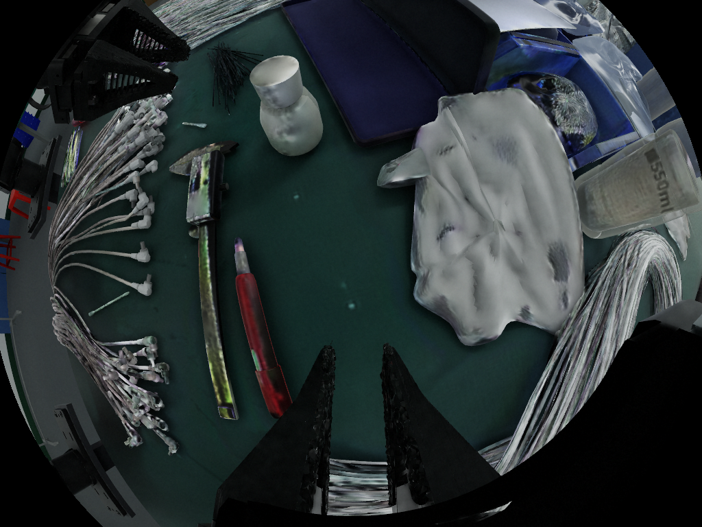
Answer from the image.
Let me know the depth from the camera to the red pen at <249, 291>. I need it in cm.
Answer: around 16.0 cm
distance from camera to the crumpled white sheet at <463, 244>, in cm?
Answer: around 14.8 cm
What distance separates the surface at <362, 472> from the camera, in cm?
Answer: around 13.8 cm
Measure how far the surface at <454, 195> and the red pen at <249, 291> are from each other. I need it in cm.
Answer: around 15.3 cm
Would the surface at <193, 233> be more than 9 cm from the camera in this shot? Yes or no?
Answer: yes
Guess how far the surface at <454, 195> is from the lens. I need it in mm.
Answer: around 152 mm
